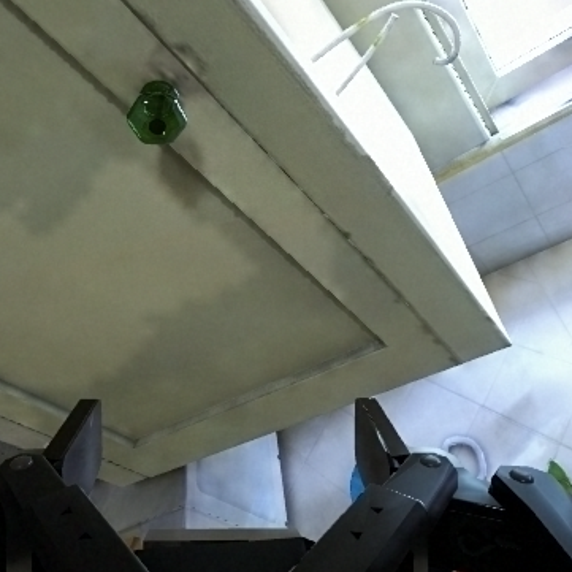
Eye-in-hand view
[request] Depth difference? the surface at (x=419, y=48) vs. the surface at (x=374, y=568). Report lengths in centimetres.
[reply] The surface at (x=419, y=48) is 50.2cm farther back.
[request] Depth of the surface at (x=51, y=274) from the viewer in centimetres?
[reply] Depth: 38.5cm.
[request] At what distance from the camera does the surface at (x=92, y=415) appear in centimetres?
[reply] 16.0cm or so.
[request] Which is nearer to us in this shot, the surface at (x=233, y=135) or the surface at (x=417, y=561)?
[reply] That's the surface at (x=417, y=561).
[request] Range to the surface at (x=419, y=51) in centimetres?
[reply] Roughly 60.0cm from the viewpoint.
